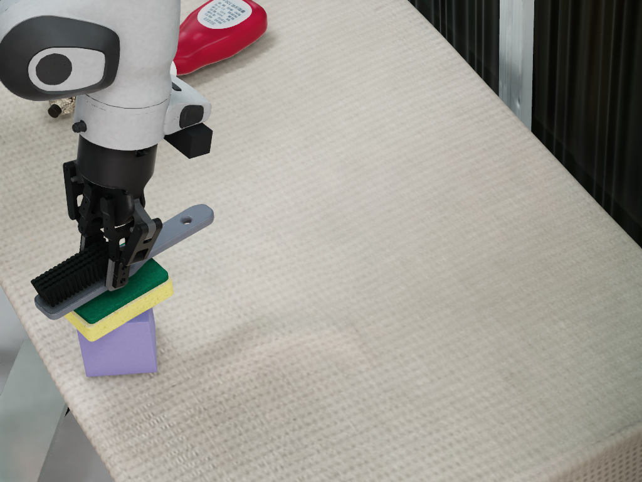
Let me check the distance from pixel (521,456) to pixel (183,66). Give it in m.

0.69

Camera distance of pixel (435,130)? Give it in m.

2.29

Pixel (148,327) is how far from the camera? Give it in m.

1.99

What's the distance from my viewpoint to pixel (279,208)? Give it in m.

2.21

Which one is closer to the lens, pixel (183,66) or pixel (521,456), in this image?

pixel (521,456)

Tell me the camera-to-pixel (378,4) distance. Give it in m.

2.46

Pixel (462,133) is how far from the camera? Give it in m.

2.28

